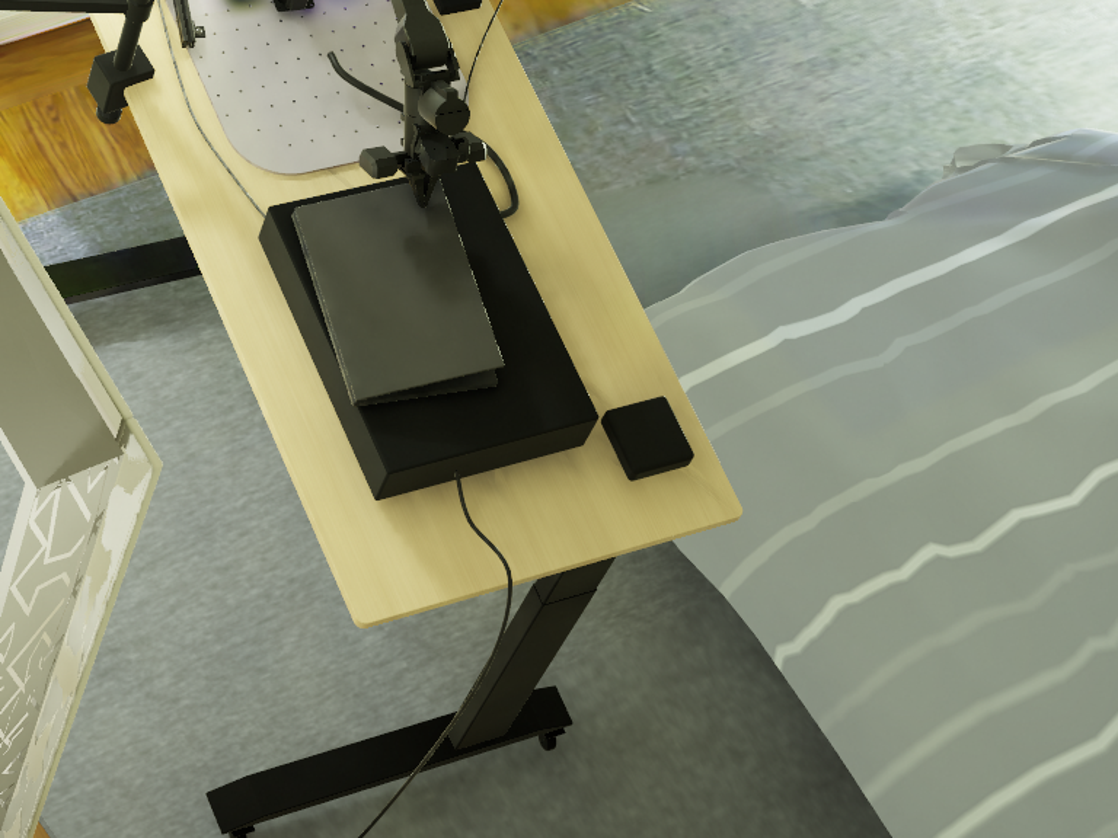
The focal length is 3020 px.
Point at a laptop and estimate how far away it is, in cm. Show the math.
Position in the image: (414, 255)
Edge pixels: (324, 319), (473, 272)
Apparent size = √((473 − 324)² + (319 − 272)²) = 156 px
Actual size ≈ 23.6 cm
Distance = focal length × actual size / apparent size = 3020 × 23.6 / 156 = 456.9 cm
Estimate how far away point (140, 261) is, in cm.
559.2
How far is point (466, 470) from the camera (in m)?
4.500
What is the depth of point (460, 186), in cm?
468.1
